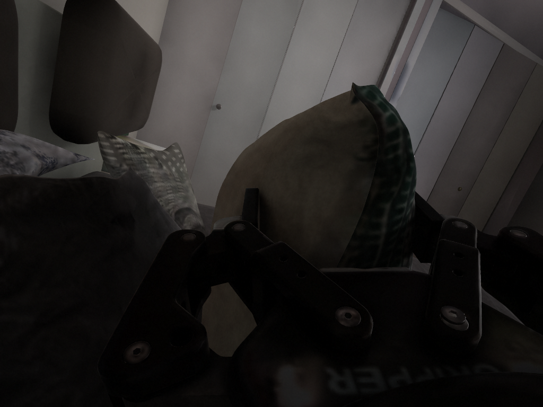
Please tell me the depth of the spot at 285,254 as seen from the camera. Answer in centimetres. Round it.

10 cm

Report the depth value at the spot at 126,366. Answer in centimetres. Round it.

7 cm

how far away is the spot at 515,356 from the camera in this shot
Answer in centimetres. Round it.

7 cm

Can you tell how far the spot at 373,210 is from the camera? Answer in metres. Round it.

0.12 m

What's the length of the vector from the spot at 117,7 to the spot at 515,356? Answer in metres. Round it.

0.94 m

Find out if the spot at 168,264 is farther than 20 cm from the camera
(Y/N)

N

